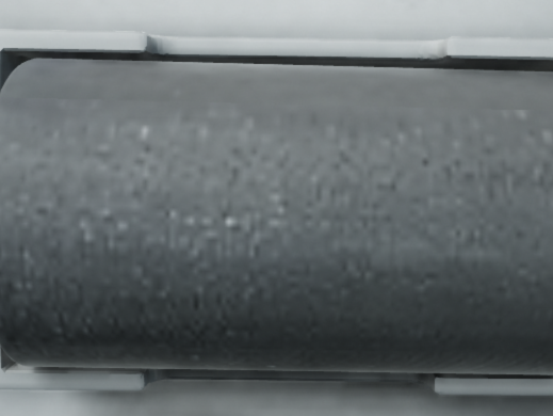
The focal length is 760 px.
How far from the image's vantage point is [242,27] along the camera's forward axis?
0.10 m

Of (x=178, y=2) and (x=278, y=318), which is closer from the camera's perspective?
(x=278, y=318)

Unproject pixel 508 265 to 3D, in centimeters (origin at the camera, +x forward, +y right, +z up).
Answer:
(6.8, 2.1, -0.5)

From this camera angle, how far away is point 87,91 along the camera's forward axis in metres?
0.07

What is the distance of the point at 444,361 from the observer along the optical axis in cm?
7.4

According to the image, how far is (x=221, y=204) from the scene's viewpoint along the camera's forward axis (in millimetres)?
68

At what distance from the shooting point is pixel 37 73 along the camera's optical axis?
0.07 m

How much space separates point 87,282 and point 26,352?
12mm

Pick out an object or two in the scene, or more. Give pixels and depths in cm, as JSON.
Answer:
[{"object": "large grey cylinder", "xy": [279, 234], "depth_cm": 6.8}]

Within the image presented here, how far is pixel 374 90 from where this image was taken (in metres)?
0.07

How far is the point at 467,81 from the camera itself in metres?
0.07

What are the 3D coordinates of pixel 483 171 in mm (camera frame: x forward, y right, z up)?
(68, 19, 3)

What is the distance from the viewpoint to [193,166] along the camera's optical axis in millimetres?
68

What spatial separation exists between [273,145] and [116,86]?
1.7 centimetres

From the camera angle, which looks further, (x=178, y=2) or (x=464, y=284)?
(x=178, y=2)

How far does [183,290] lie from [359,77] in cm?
2.7
